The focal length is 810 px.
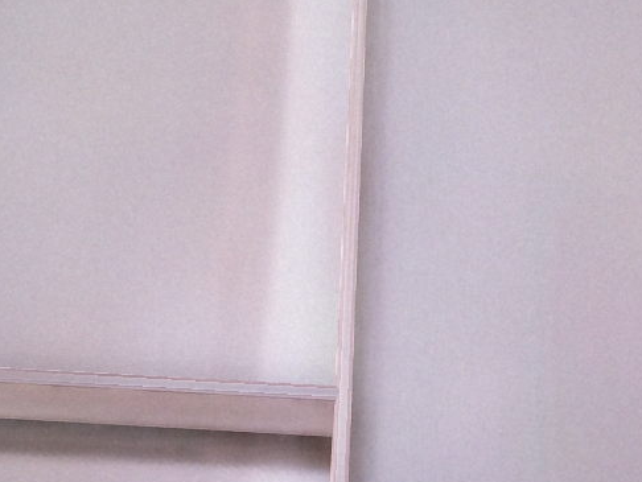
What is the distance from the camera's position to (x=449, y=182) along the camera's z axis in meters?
0.139

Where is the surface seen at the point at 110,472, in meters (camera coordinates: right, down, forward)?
(-0.031, 0.035, 0.120)

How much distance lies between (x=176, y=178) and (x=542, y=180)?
0.063 m

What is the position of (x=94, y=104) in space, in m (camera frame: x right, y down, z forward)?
(-0.041, -0.024, 0.145)

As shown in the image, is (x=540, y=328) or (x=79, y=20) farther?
(x=79, y=20)

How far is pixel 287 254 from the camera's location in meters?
0.134

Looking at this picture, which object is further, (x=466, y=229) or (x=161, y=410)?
(x=466, y=229)

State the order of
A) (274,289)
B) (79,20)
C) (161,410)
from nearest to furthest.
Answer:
(161,410) → (274,289) → (79,20)

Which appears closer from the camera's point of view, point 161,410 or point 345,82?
point 161,410

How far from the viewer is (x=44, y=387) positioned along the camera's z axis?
99 mm

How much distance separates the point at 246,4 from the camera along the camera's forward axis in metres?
0.153

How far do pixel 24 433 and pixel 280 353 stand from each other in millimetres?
41

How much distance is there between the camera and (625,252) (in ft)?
0.439

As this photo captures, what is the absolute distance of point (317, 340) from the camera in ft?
0.419

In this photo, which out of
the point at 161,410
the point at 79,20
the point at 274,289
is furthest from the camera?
the point at 79,20

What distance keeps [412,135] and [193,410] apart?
6.3 centimetres

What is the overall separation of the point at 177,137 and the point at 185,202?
1.3 cm

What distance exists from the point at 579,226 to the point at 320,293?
0.147 feet

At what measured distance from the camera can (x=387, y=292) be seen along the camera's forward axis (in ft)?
0.430

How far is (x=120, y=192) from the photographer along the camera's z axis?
0.453ft

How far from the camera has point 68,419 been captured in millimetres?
120

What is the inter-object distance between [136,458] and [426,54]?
3.41 inches

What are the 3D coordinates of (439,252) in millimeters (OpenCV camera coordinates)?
(20, 2, 134)
